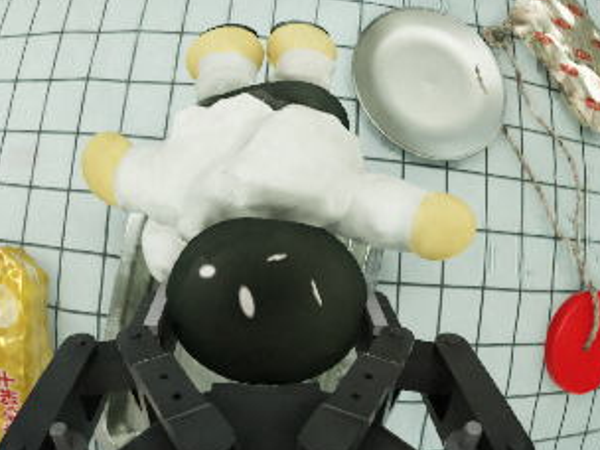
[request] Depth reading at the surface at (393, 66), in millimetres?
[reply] About 320 mm
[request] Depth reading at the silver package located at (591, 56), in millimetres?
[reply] About 300 mm
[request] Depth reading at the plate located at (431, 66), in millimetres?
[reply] About 323 mm
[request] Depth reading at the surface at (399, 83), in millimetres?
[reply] About 319 mm
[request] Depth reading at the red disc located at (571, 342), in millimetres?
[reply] About 303 mm
